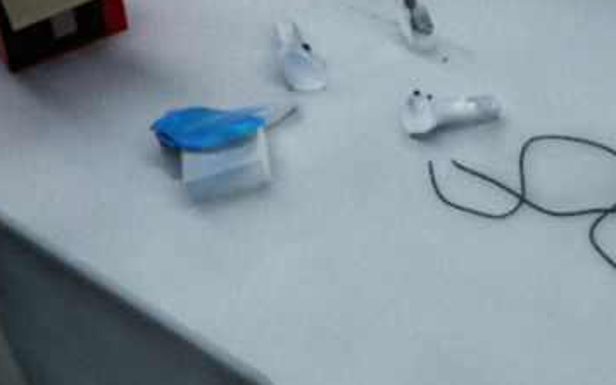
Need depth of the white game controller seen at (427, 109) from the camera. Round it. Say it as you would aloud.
one hundred seventy-four centimetres

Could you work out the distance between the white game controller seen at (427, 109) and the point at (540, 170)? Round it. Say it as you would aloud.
sixteen centimetres

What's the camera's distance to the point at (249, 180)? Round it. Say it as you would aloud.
one hundred seventy-one centimetres

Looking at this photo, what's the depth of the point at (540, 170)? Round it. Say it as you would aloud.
one hundred seventy-one centimetres

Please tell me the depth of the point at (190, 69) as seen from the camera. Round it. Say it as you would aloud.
one hundred ninety centimetres

